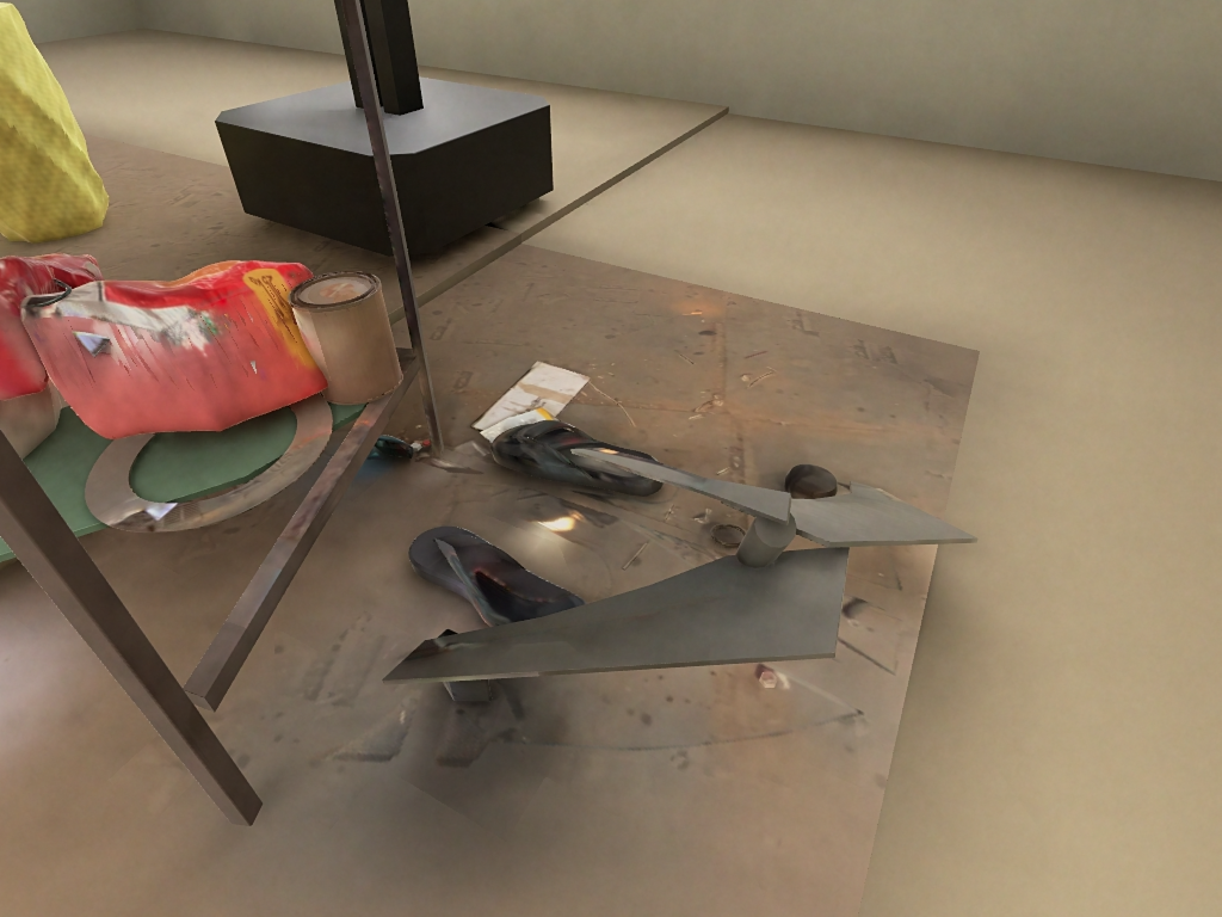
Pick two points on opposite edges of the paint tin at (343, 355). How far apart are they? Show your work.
Real span ≈ 9.5 cm
Opposite edges: (316, 363), (393, 343)
Apparent span = √((393 − 316)² + (363 − 343)²) = 80 px
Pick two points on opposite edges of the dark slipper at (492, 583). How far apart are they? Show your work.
Real span ≈ 8.1 cm
Opposite edges: (477, 609), (509, 556)
Apparent span = √((509 − 477)² + (609 − 556)²) = 62 px
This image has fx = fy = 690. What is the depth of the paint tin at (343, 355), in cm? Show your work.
Depth = focal length × real span / apparent span = 690 × 9.5 / 80 = 81.9 cm
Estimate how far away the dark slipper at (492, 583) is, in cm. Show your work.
Depth = focal length × real span / apparent span = 690 × 8.1 / 62 = 90.1 cm
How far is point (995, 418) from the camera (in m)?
1.181
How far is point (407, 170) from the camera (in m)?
1.397
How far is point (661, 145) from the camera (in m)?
2.320
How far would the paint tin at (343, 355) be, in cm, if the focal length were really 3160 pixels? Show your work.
Depth = focal length × real span / apparent span = 3160 × 9.5 / 80 = 375.2 cm
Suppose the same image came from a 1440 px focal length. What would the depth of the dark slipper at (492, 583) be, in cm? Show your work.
Depth = focal length × real span / apparent span = 1440 × 8.1 / 62 = 188.1 cm
